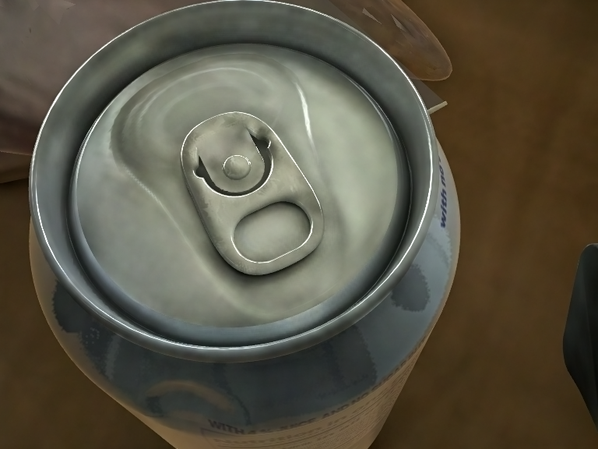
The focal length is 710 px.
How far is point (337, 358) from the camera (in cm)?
9.1
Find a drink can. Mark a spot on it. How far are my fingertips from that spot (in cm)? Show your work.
Where the fingertips would meet: pixel (278, 247), depth ≈ 11.5 cm
Drink can: pixel (328, 238), depth ≈ 9.3 cm
Forward = object depth − fingertip depth = 9.3 − 11.5 = -2.2 cm
Right of the fingertips ≈ 0.7 cm
Down from the fingertips ≈ -0.2 cm
Distance = √(forward² + right² + down²) = √((-2.2)² + 0.7² + (-0.2)²) = 2.3 cm
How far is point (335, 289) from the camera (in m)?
0.091
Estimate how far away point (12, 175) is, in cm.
22.5
